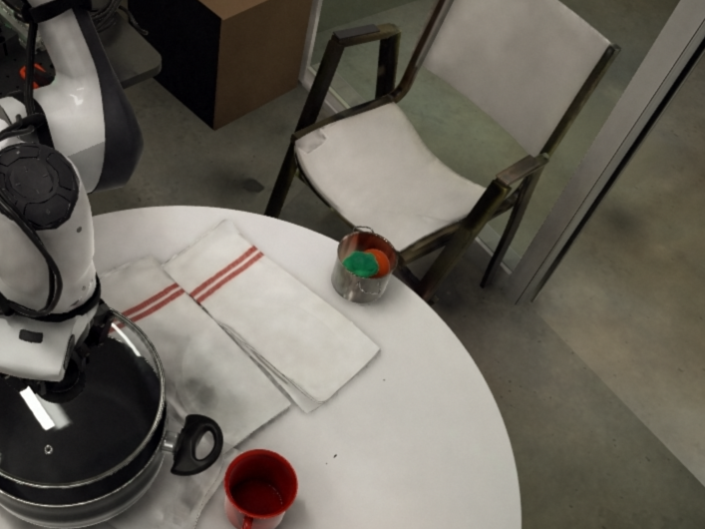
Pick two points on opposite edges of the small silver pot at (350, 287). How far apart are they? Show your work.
Real span ≈ 11.2 cm
Edge pixels: (345, 299), (377, 234)
Span in the image = sqrt((377 - 345)^2 + (299 - 234)^2) = 72 px
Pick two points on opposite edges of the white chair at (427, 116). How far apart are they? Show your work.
Real span ≈ 57.3 cm
Edge pixels: (322, 57), (539, 178)
Span in the image = sqrt((539 - 322)^2 + (178 - 57)^2) = 248 px
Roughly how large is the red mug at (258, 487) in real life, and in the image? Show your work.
Real span ≈ 10.6 cm
Edge pixels: (244, 452), (274, 527)
Span in the image = sqrt((274 - 244)^2 + (527 - 452)^2) = 81 px
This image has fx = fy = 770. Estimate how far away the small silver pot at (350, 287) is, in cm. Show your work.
Distance from the camera = focal length * real span / span in the image = 770 * 11.2 / 72 = 119.8 cm
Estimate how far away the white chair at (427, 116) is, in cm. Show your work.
Distance from the camera = focal length * real span / span in the image = 770 * 57.3 / 248 = 177.9 cm
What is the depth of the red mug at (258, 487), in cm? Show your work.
Distance from the camera = focal length * real span / span in the image = 770 * 10.6 / 81 = 100.8 cm
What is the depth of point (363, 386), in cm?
112.1
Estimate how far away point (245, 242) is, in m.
1.222
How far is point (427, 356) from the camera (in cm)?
116.3
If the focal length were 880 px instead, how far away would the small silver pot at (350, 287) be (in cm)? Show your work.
Distance from the camera = focal length * real span / span in the image = 880 * 11.2 / 72 = 136.9 cm
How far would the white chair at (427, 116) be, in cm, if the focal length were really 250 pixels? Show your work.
Distance from the camera = focal length * real span / span in the image = 250 * 57.3 / 248 = 57.8 cm
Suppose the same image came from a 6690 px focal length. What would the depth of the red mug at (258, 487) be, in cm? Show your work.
Distance from the camera = focal length * real span / span in the image = 6690 * 10.6 / 81 = 875.5 cm
